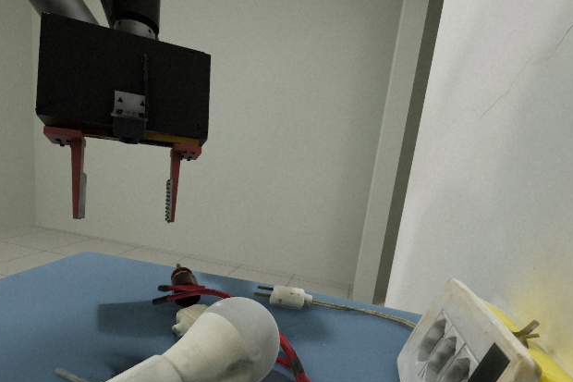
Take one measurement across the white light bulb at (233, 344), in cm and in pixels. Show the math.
Actual size ≈ 6.5 cm
Edges: (177, 372), (276, 323)
Apparent size = √((276 - 177)² + (372 - 323)²) = 110 px
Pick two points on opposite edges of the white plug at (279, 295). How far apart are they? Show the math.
Actual size ≈ 6.1 cm
Edges: (254, 292), (311, 300)
Apparent size = √((311 - 254)² + (300 - 292)²) = 58 px
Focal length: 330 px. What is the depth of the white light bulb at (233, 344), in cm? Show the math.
Distance = focal length × actual size / apparent size = 330 × 6.5 / 110 = 19.5 cm
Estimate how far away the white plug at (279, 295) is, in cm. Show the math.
Distance = focal length × actual size / apparent size = 330 × 6.1 / 58 = 34.7 cm
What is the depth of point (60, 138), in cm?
29.3
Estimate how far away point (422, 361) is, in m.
0.24
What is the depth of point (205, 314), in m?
0.21
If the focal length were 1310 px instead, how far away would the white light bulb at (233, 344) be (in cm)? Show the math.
Distance = focal length × actual size / apparent size = 1310 × 6.5 / 110 = 77.4 cm
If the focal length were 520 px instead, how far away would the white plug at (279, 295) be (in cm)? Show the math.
Distance = focal length × actual size / apparent size = 520 × 6.1 / 58 = 54.7 cm
